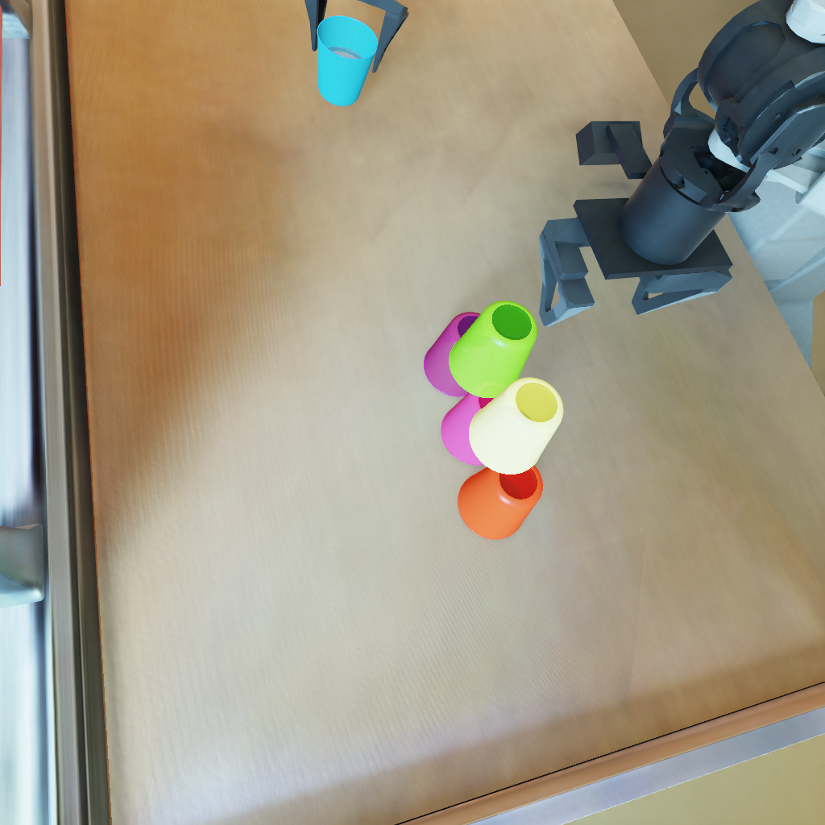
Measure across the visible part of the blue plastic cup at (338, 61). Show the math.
Actual size ≈ 7.0 cm
Edge pixels: (317, 61), (372, 61)
Apparent size = 372 − 317 = 55 px
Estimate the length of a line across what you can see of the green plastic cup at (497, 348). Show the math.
Actual size ≈ 10.2 cm
Edge pixels: (463, 388), (529, 311)
Apparent size = √((529 − 463)² + (388 − 311)²) = 101 px
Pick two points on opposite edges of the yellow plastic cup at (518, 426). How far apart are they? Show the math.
Actual size ≈ 6.7 cm
Edge pixels: (492, 400), (542, 450)
Apparent size = √((542 − 492)² + (450 − 400)²) = 71 px
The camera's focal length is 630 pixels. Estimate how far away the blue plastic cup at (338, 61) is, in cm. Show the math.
Distance = focal length × actual size / apparent size = 630 × 7.0 / 55 = 80.2 cm
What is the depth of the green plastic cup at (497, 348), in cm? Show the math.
Distance = focal length × actual size / apparent size = 630 × 10.2 / 101 = 63.6 cm
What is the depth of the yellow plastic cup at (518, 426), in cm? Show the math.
Distance = focal length × actual size / apparent size = 630 × 6.7 / 71 = 59.5 cm
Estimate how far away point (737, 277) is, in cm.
92.2
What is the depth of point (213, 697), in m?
0.561
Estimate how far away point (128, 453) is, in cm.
63.6
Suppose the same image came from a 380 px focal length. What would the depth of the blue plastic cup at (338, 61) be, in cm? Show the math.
Distance = focal length × actual size / apparent size = 380 × 7.0 / 55 = 48.4 cm
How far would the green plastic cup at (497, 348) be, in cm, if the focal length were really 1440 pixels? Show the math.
Distance = focal length × actual size / apparent size = 1440 × 10.2 / 101 = 145.4 cm
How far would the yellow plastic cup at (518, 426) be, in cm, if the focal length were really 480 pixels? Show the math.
Distance = focal length × actual size / apparent size = 480 × 6.7 / 71 = 45.3 cm
